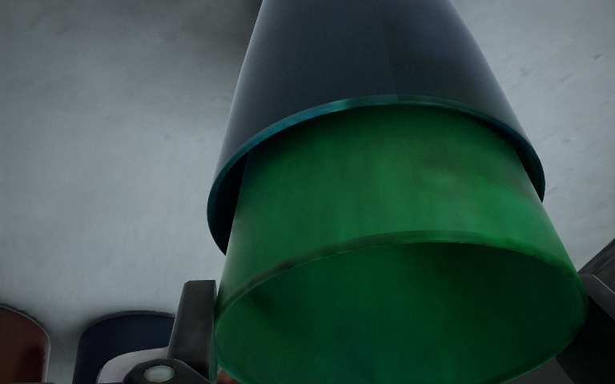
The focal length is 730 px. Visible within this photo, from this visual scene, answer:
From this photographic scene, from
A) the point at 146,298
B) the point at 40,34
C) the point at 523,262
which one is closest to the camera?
the point at 523,262

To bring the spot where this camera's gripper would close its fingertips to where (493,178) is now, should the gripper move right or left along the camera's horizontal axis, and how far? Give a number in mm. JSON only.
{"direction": "right", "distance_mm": 18}

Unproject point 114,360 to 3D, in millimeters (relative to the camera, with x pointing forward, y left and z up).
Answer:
(130, 34, -30)

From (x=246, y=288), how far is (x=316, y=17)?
0.069 metres

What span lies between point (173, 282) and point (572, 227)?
187 mm

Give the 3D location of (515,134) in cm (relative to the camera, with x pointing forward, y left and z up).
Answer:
(15.2, -4.3, 1.2)

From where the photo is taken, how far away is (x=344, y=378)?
7.42 inches

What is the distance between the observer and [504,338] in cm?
18.0

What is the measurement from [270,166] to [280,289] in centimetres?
4.8

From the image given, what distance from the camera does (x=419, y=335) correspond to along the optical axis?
193 mm

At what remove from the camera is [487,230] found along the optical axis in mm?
128

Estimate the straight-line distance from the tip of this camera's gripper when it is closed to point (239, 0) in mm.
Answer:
102

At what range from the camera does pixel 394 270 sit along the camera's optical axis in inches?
8.00

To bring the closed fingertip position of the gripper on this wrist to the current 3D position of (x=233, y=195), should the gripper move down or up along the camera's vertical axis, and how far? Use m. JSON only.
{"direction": "up", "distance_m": 0.024}

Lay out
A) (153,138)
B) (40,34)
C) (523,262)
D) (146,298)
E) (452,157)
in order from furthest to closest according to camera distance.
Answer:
(146,298)
(153,138)
(40,34)
(523,262)
(452,157)

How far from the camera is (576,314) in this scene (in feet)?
0.507

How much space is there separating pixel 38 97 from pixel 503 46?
6.17 inches

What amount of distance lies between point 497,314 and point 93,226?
0.189m

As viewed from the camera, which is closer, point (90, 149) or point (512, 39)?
point (512, 39)

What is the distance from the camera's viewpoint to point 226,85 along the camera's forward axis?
24.8 centimetres

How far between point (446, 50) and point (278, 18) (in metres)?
0.044

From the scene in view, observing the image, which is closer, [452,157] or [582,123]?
[452,157]

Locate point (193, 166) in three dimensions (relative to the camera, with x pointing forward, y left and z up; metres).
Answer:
(0.282, 0.044, 0.010)

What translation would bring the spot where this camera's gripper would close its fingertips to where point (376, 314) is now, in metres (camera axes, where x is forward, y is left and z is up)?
(0.024, -0.001, -0.008)

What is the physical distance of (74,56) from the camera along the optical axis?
23.5cm

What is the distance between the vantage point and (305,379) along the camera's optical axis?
18.4 cm

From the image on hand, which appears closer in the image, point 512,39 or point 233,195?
point 233,195
